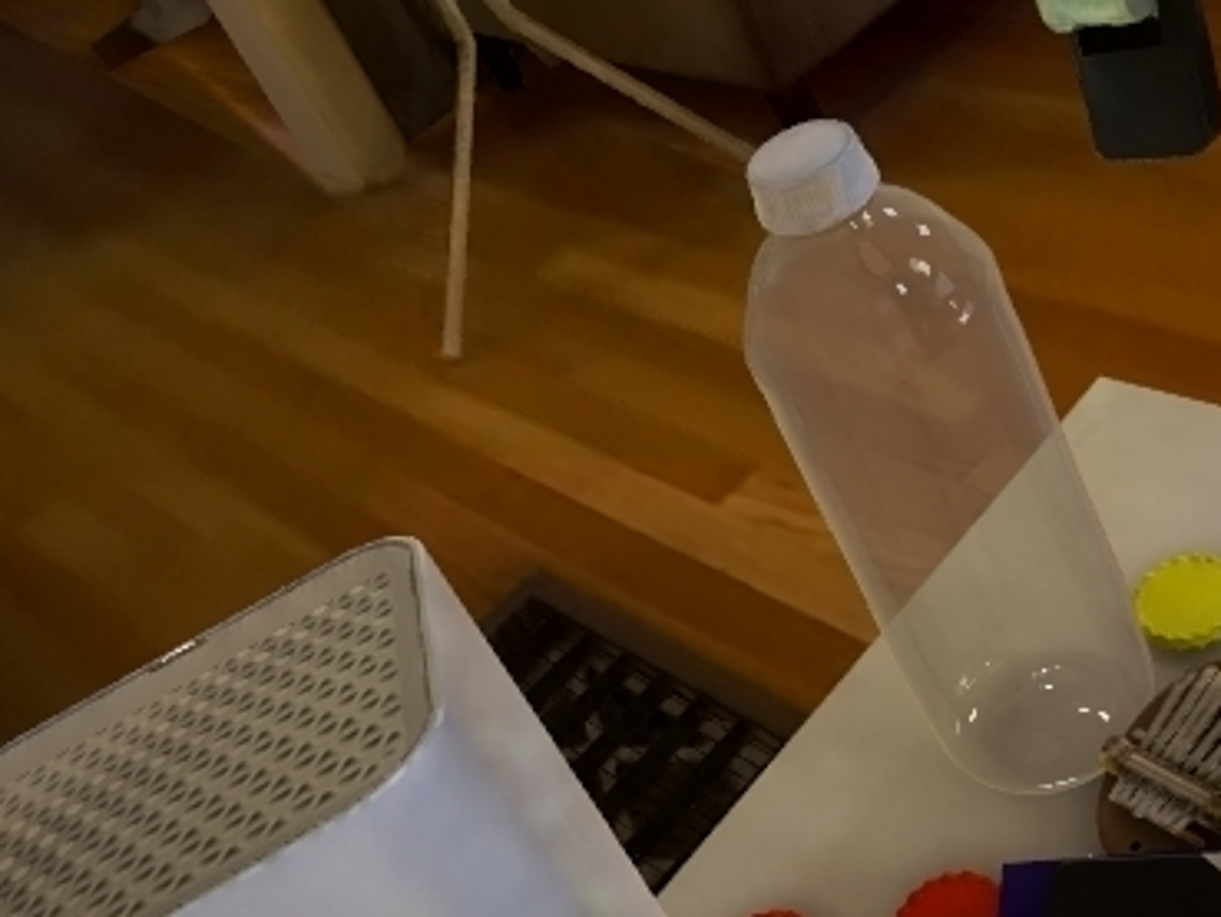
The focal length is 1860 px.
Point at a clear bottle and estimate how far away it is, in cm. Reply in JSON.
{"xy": [875, 388], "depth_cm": 41.4}
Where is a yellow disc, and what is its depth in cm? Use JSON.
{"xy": [1192, 590], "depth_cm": 53.2}
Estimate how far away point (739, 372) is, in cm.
182.9
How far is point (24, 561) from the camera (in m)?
2.050
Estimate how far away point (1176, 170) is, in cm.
182.8
